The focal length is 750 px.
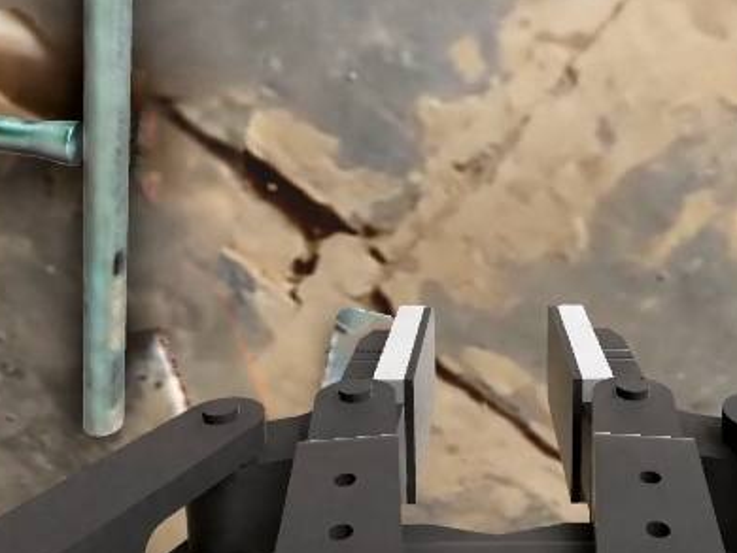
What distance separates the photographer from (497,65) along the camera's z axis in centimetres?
21.4

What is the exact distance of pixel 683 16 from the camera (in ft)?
0.66

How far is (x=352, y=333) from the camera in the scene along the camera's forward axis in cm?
25.5

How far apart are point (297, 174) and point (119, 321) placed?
7.3cm

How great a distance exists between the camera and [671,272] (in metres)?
0.23

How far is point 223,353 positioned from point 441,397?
7.4cm

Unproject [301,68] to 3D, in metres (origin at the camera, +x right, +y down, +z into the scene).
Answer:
(-0.020, -0.062, 0.222)

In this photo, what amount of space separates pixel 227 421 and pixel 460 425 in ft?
0.54

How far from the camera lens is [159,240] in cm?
25.1

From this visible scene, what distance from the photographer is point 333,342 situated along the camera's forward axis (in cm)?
25.7

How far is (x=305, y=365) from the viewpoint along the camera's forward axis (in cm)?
26.4

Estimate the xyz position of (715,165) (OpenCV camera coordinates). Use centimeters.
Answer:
(10.7, -3.4, 21.8)

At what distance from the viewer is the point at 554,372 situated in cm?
14.6

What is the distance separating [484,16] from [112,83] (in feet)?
0.35

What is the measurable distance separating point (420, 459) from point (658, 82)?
5.46 inches

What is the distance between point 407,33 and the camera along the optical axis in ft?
0.70

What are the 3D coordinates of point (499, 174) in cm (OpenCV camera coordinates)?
(4.1, -3.2, 22.8)
